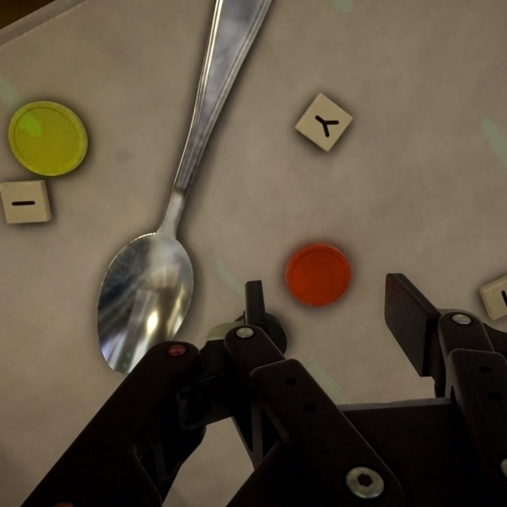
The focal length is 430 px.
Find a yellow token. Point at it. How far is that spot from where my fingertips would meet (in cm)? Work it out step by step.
Where the fingertips would meet: pixel (323, 296), depth ≈ 17.0 cm
Yellow token: pixel (47, 134), depth ≈ 19.0 cm
Ahead = object depth - fingertip depth = 19.0 - 17.0 = 2.0 cm
Right of the fingertips ≈ -12.0 cm
Down from the fingertips ≈ -6.8 cm
Straight-line distance = √(ahead² + right² + down²) = √(2.0² + (-12.0)² + (-6.8)²) = 13.9 cm
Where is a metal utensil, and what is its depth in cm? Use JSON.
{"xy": [126, 312], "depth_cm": 21.3}
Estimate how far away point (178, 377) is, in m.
0.104
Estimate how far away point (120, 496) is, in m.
0.073
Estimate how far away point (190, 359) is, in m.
0.109
